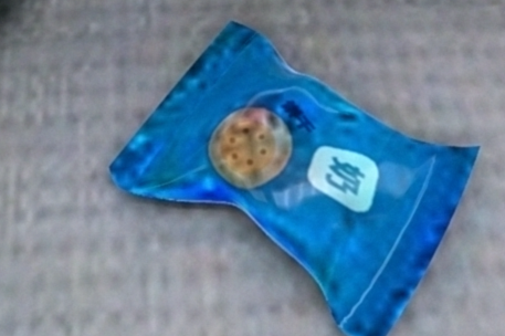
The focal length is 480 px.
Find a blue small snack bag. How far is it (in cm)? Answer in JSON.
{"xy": [323, 177], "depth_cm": 13.6}
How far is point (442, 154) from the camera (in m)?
0.150
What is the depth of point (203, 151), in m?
0.141
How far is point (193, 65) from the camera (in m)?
0.164
